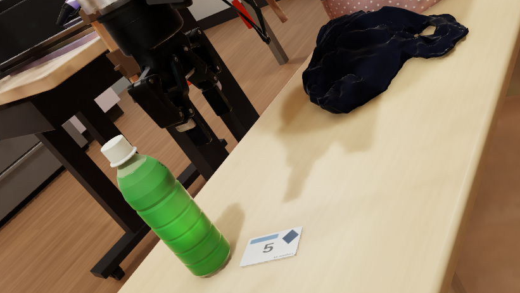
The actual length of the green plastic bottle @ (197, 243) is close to 18 cm.
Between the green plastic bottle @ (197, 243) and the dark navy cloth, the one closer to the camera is the green plastic bottle.
